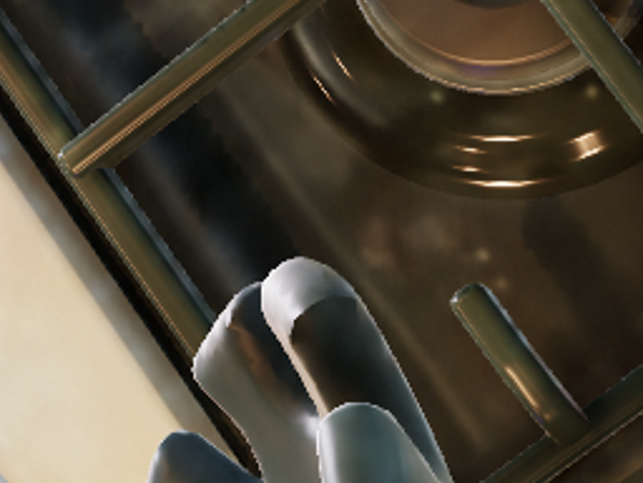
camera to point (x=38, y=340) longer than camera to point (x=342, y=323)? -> yep
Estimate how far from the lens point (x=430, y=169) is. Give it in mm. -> 502 millimetres from the camera.
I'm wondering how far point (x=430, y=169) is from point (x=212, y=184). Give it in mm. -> Approximately 60 millimetres.
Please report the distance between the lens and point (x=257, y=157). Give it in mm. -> 516 millimetres.
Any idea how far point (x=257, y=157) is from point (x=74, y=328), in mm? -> About 69 millimetres.
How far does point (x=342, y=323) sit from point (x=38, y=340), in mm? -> Around 363 millimetres, point to point.
